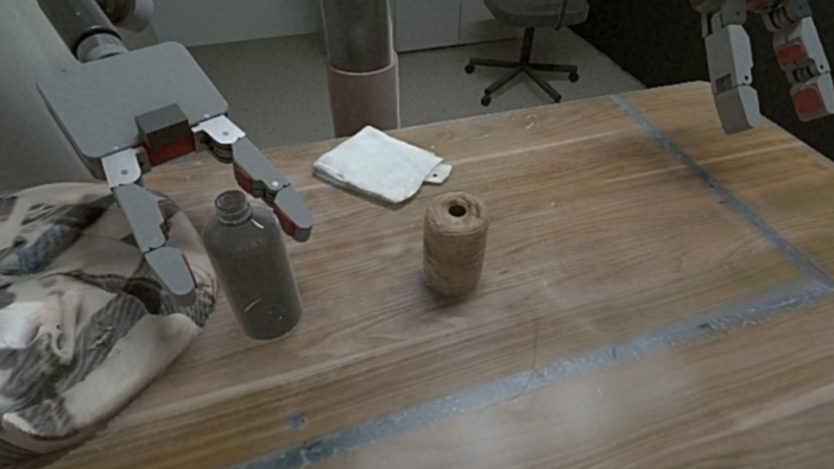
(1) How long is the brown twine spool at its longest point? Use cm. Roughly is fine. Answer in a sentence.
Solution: Based on the photo, the length of the brown twine spool is estimated at 12 centimetres.
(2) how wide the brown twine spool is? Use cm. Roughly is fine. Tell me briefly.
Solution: Width-wise, the brown twine spool comes in at 7 centimetres.
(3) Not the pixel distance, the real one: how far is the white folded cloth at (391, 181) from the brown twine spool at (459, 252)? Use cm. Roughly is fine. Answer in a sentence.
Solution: Between the white folded cloth at (391, 181) and the brown twine spool at (459, 252), the distance is 22 centimetres.
